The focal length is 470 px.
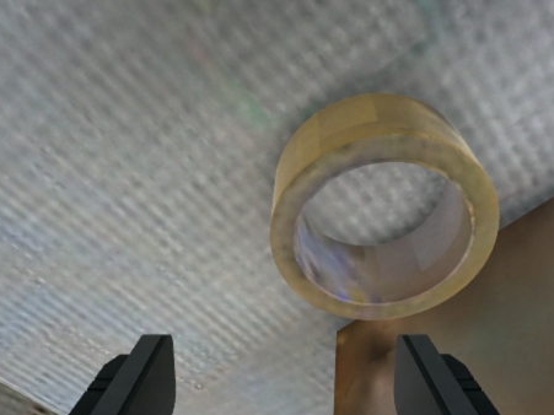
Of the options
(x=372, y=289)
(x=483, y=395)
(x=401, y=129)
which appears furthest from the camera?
(x=372, y=289)

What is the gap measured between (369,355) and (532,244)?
10.4cm

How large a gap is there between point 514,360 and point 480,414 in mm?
121

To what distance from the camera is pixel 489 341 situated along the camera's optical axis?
8.24 inches

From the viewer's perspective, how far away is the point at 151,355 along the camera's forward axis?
0.108m

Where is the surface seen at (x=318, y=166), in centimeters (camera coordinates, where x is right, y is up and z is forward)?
(1.7, 1.6, 18.5)

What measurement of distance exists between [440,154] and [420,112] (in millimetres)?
28

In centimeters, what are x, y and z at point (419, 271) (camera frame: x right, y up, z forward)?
(7.1, -3.2, 23.1)

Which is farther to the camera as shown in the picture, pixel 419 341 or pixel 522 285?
pixel 522 285

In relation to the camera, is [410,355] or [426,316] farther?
[426,316]

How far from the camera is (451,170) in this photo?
184mm

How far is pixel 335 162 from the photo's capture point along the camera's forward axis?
7.24 inches

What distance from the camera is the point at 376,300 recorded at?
0.226 metres

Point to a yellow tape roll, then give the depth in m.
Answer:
[463, 205], 0.207 m

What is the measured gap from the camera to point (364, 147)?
18.0 centimetres

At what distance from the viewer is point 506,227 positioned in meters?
0.251

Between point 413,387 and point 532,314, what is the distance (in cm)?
12.8

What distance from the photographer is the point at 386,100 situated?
0.678ft
